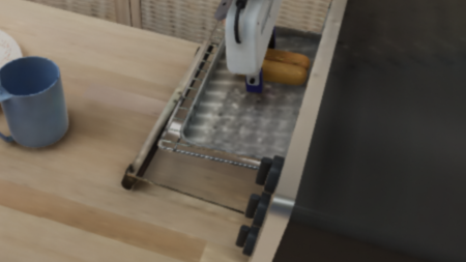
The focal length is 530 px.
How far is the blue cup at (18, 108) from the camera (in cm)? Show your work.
Actual size ≈ 11.4 cm
Edge pixels: (10, 61), (25, 145)
Size in the image = √((25 - 10)² + (145 - 61)²) = 85 px
Distance = focal length · actual size / size in the image = 530 · 11.4 / 85 = 71.1 cm
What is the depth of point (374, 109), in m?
0.515
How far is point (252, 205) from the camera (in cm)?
52.3
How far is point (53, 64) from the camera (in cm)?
69.9
